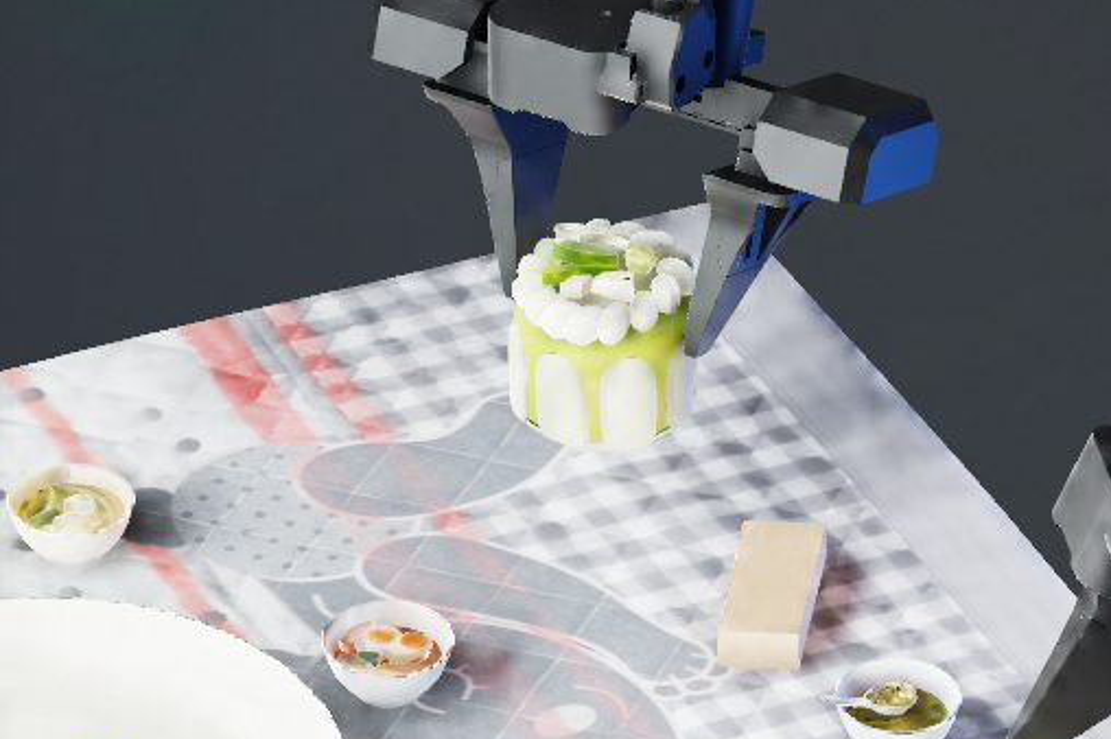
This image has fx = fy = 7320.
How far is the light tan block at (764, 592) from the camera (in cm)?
244.0
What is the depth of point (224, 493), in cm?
248.2
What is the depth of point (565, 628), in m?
2.43
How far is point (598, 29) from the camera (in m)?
2.33
